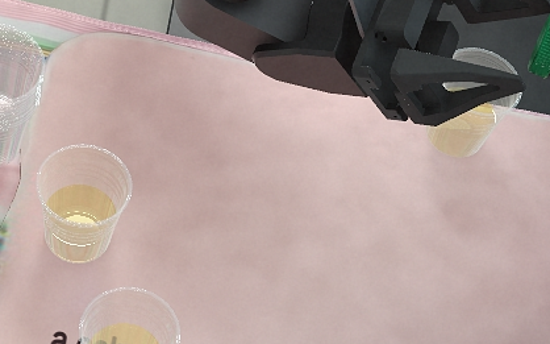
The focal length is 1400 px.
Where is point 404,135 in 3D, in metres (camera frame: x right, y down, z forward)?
(0.105, -0.030, 1.144)

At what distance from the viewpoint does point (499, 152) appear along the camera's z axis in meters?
1.15

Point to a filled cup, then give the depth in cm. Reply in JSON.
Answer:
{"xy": [90, 199], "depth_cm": 101.7}

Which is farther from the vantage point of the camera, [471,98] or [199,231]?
[199,231]

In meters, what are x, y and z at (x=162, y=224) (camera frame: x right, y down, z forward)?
(-0.084, 0.039, 1.051)

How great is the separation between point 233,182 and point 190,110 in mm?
74

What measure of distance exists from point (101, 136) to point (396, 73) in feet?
0.96

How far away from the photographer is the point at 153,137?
42.89 inches

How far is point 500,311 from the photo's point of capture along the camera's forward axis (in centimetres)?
106.9

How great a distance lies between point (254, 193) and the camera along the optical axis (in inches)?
42.53

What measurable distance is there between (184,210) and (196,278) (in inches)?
2.27

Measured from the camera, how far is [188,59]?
3.757 feet

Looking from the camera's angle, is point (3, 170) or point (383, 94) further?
point (3, 170)

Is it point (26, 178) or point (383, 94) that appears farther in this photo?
point (26, 178)

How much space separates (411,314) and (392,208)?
9.0 centimetres

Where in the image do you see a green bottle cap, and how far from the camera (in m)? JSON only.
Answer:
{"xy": [541, 52], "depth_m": 0.853}

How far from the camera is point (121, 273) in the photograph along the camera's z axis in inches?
40.34

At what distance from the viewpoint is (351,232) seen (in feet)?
3.54

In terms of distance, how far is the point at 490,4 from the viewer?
0.93 m
